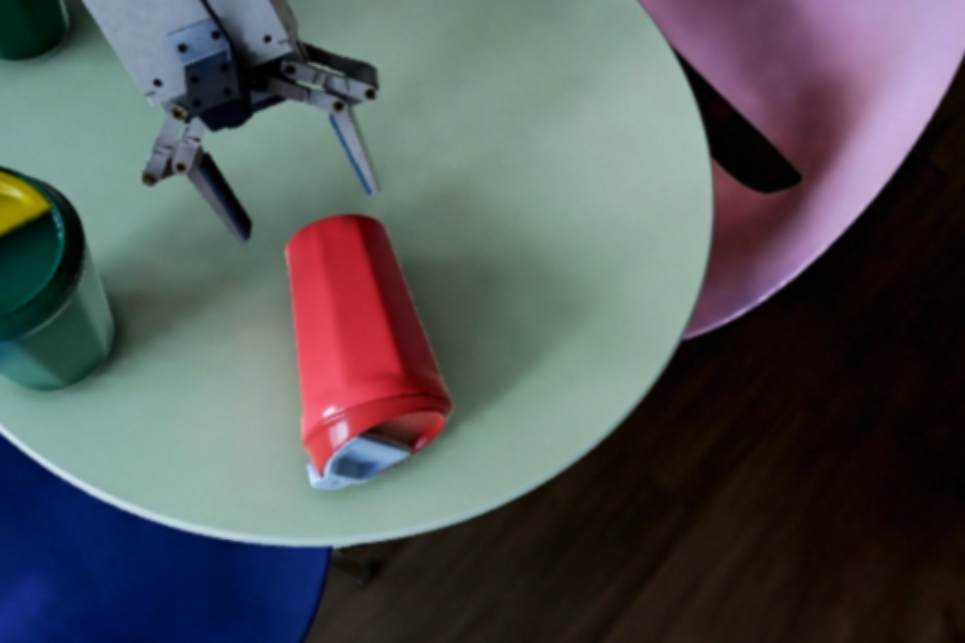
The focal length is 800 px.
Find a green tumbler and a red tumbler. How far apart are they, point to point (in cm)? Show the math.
Green tumbler: at (73, 351), depth ~ 43.9 cm
Red tumbler: at (348, 320), depth ~ 45.0 cm
Difference in the image plane ~ 15.0 cm
Depth difference = 45.0 - 43.9 = 1.1 cm
Straight-line distance = sqrt(difference in the image plane**2 + depth difference**2) = sqrt(15.0**2 + 1.1**2) = 15.0 cm
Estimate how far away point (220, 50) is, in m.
0.400
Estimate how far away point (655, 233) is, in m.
0.604
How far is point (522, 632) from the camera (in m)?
1.079
